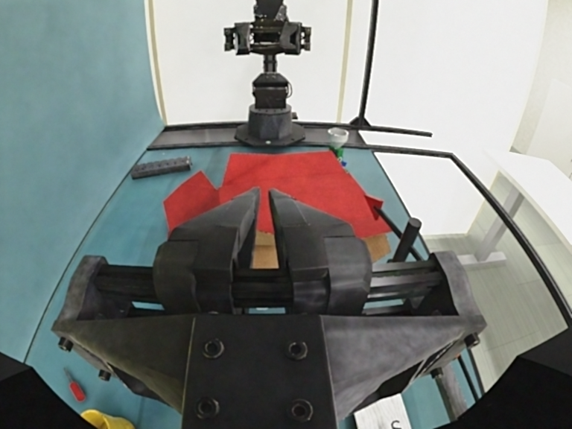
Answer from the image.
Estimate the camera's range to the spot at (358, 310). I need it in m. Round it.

0.09 metres

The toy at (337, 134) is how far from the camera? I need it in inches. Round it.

25 inches

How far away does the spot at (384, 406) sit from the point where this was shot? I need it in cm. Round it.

24 centimetres

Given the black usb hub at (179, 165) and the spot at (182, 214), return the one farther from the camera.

the black usb hub at (179, 165)

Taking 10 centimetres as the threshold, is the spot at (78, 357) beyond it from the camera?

yes

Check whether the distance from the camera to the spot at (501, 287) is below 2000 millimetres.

yes

